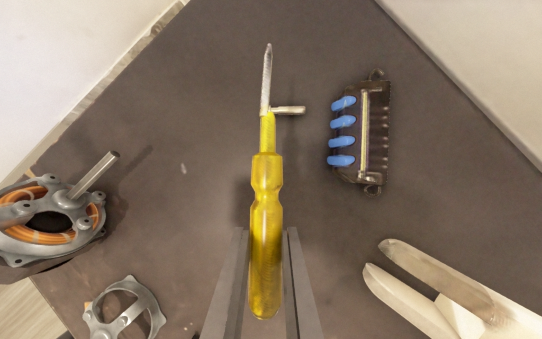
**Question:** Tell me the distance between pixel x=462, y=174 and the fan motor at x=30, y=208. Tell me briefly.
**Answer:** Best guess: 34.8 centimetres.

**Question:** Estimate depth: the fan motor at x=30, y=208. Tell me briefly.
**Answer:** Roughly 12.8 centimetres from the viewpoint.

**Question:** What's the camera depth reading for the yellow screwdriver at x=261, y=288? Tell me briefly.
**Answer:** 8.1 centimetres.

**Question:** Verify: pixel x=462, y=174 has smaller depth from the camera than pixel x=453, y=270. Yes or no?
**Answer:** No

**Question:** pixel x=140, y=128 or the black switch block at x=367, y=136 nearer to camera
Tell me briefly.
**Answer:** The black switch block at x=367, y=136, by the look of it.

